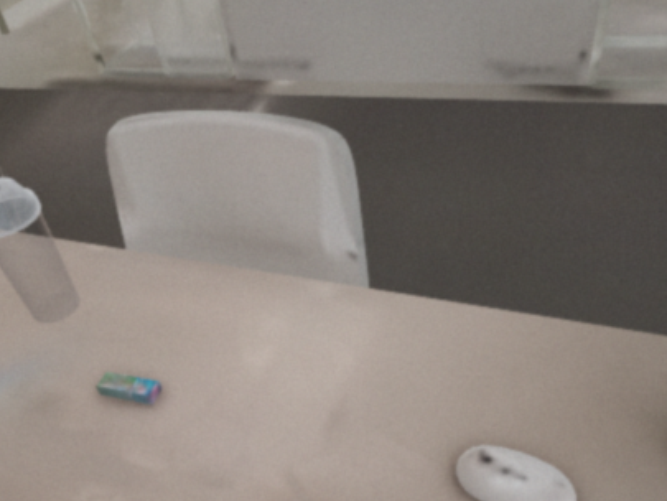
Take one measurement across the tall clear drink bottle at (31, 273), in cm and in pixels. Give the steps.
Actual span ≈ 7.5 cm
Edge pixels: (11, 283), (62, 260)
Span in the image = √((62 - 11)² + (283 - 260)²) = 56 px
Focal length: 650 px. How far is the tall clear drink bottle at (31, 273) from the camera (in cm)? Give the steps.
Distance = focal length × actual span / span in the image = 650 × 7.5 / 56 = 87.1 cm
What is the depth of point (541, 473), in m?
0.645
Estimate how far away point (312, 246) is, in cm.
110.2
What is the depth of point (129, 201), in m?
1.169
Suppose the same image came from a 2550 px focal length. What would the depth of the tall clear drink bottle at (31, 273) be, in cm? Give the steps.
Distance = focal length × actual span / span in the image = 2550 × 7.5 / 56 = 341.5 cm
